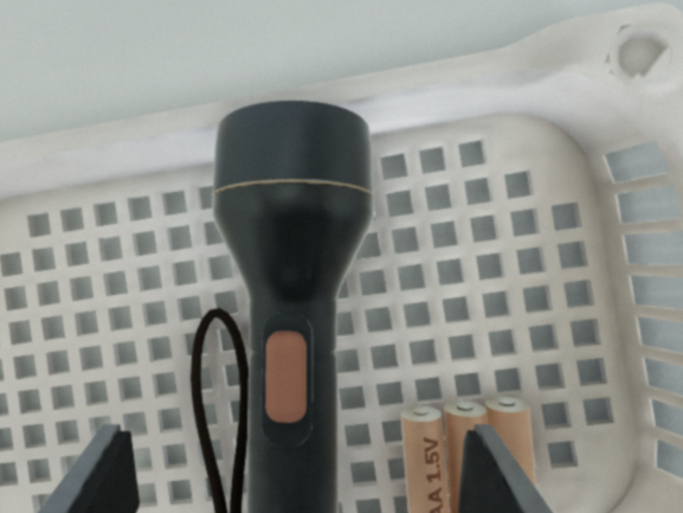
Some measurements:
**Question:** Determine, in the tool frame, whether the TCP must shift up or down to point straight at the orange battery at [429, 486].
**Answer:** For pointing at the orange battery at [429, 486], the required vertical shift in the end effector's frame is down.

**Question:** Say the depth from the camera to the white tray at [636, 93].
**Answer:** Somewhere near 12.8 centimeters.

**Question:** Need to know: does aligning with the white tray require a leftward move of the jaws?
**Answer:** no

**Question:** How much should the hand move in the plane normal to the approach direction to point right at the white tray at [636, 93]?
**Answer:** It's 9.8 centimeters to the right and 9.0 centimeters up.

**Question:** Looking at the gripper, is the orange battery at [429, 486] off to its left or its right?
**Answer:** Right, no doubt.

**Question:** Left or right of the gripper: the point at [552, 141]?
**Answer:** Right, no doubt.

